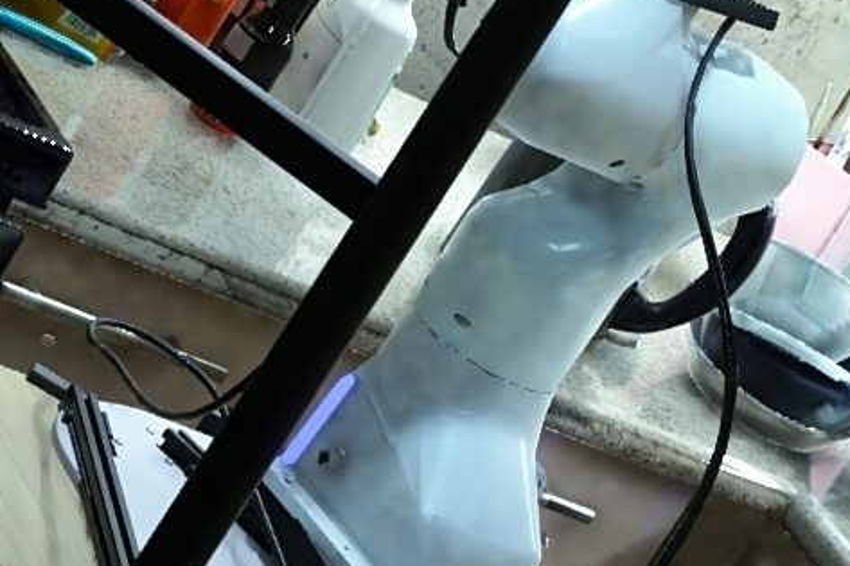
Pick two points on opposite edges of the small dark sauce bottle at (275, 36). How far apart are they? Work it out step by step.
Physical size: about 4.7 cm
Endpoints: (244, 16), (294, 49)
Size in pixels = sqrt((294 - 244)^2 + (49 - 16)^2) = 60 px
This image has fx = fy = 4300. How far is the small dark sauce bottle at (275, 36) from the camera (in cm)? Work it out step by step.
Distance from the camera = focal length * physical size / size in pixels = 4300 * 4.7 / 60 = 336.8 cm
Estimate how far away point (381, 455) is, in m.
2.730
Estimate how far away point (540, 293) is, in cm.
272.8
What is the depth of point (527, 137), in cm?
269.4
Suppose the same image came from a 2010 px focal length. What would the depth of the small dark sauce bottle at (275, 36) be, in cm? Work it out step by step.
Distance from the camera = focal length * physical size / size in pixels = 2010 * 4.7 / 60 = 157.4 cm
